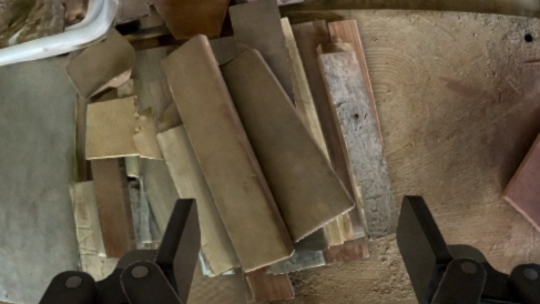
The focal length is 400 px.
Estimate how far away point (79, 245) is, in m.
0.524
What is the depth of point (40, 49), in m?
0.427
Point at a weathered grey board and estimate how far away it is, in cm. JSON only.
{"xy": [352, 84], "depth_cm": 46.3}
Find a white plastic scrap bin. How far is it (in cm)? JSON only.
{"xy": [112, 8], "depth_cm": 42.8}
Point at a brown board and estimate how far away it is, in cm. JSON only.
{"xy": [244, 192], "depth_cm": 40.2}
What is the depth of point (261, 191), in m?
0.397
